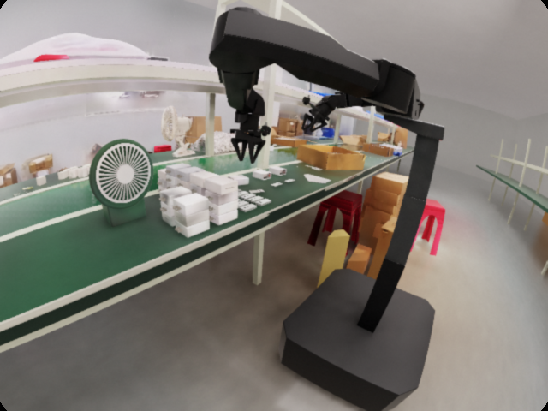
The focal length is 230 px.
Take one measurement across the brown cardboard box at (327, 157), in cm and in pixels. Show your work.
Actual size ≈ 42.7 cm
Opposite edges: (297, 155), (364, 160)
Size in pixels = √((364 - 297)² + (160 - 155)²) = 67 px
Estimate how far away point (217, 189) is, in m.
0.519
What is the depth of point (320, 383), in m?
0.738
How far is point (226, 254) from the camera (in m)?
1.700
